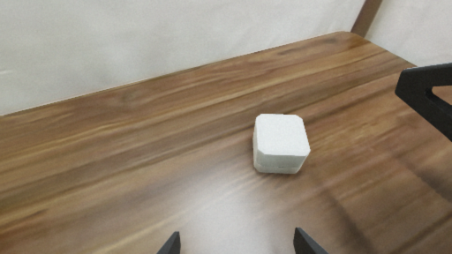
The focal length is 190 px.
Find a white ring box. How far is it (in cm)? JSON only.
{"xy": [280, 142], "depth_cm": 18.4}
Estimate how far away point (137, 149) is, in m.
0.230
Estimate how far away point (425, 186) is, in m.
0.197
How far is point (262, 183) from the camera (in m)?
0.202
